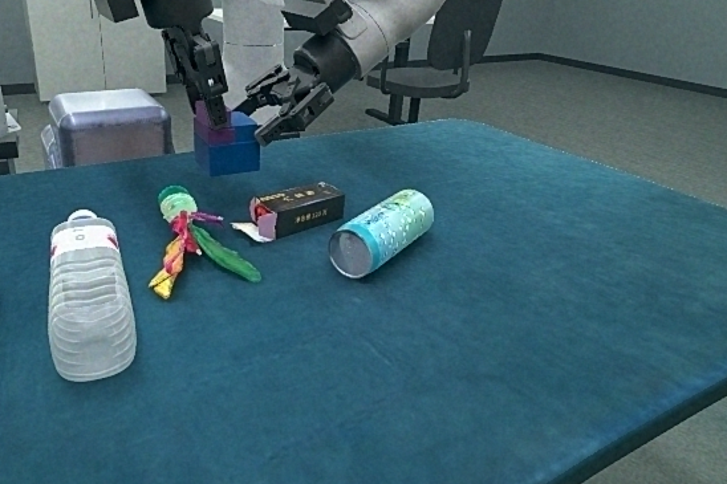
### In this picture, how far from the camera is the purple block at (x=227, y=138)? Use a full sentence.
From the lens, the purple block at (x=227, y=138) is about 25.8 inches away.

### Tell me how far into the scene the light blue drink can at (x=366, y=231) sits, measured from the camera. Use a full sentence.
The distance from the camera to the light blue drink can at (x=366, y=231) is 22.0 inches.

